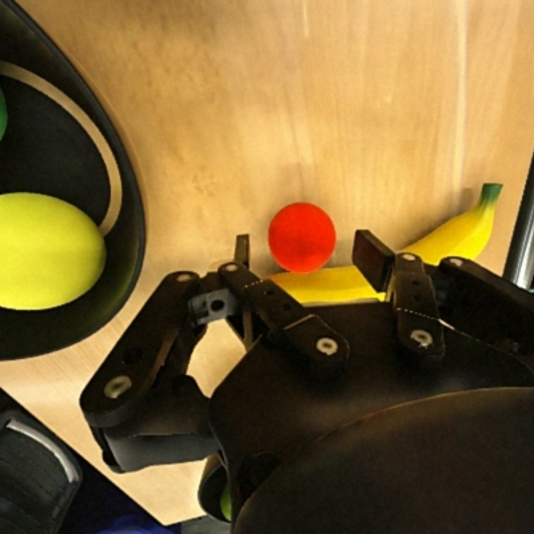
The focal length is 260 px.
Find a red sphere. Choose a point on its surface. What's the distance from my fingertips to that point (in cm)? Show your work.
Where the fingertips would meet: at (300, 243), depth ≈ 16.4 cm
Red sphere: at (305, 235), depth ≈ 14.6 cm
Ahead = object depth − fingertip depth = 14.6 − 16.4 = -1.8 cm
Right of the fingertips ≈ 0.2 cm
Down from the fingertips ≈ -0.3 cm
Total distance = √(ahead² + right² + down²) = √((-1.8)² + 0.2² + (-0.3)²) = 1.8 cm
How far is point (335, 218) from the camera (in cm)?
19.2
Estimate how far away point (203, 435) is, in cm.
6.1
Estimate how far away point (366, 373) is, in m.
0.067
